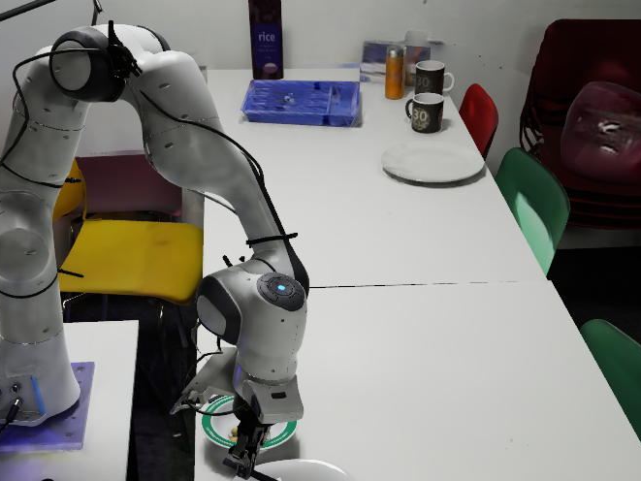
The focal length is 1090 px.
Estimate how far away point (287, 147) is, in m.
2.988
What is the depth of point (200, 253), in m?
3.124
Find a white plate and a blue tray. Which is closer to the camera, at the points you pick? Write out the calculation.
White plate: at (400, 158), depth ≈ 286.7 cm
Blue tray: at (318, 101), depth ≈ 320.8 cm
Compare the depths: 286.7 < 320.8
Closer to the camera: white plate
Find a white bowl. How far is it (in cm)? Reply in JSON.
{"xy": [299, 471], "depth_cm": 174.1}
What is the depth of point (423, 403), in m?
1.937
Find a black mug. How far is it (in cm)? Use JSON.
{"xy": [429, 106], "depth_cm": 298.2}
